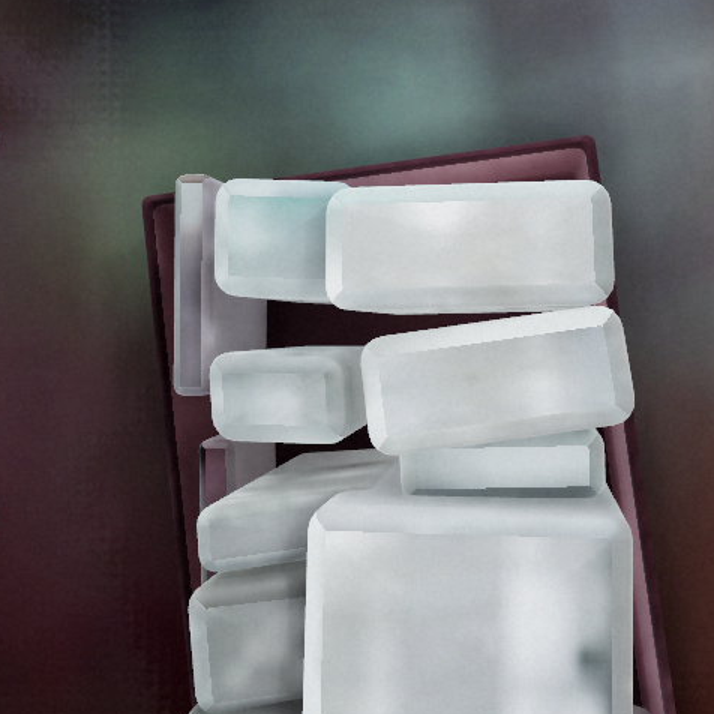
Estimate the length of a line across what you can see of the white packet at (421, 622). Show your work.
Real size ≈ 5.1 cm
Edges: (306, 619), (632, 630)
Size in the image = sqrt((632 - 306)^2 + (630 - 619)^2) = 326 px
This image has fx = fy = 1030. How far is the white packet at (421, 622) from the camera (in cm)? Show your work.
Depth = focal length * real size / size in the image = 1030 * 5.1 / 326 = 16.1 cm
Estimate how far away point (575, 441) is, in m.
0.17
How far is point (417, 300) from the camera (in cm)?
17.3
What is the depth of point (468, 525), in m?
0.16
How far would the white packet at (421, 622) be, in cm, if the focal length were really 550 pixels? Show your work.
Depth = focal length * real size / size in the image = 550 * 5.1 / 326 = 8.6 cm
